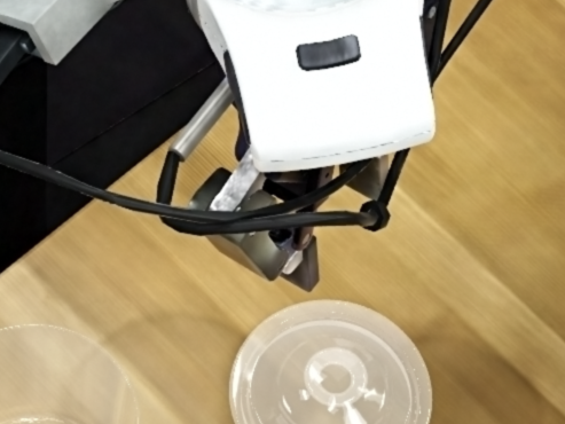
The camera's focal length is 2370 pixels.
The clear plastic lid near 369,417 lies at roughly 1.069 meters from the camera.
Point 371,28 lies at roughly 0.809 meters from the camera.
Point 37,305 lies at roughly 1.102 meters from the camera.
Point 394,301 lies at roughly 1.119 meters from the camera.
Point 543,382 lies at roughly 1.108 meters from the camera.
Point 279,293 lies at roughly 1.115 meters from the camera.
